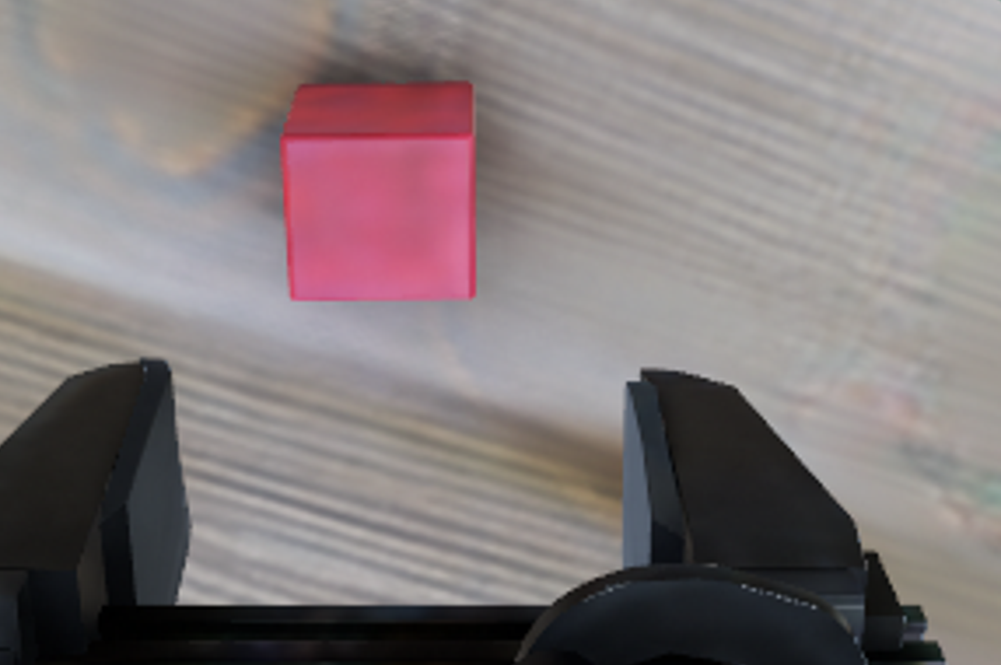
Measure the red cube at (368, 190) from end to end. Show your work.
Actual span ~ 3.0 cm
Edge pixels: (283, 190), (476, 190)
Span in pixels = 476 - 283 = 193 px
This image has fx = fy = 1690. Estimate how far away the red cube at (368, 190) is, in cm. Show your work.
Distance from the camera = focal length * actual span / span in pixels = 1690 * 3.0 / 193 = 26.3 cm
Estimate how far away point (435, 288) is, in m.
0.274
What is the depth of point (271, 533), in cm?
32.8
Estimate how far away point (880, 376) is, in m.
0.313
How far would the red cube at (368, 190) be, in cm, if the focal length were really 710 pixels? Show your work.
Distance from the camera = focal length * actual span / span in pixels = 710 * 3.0 / 193 = 11.0 cm
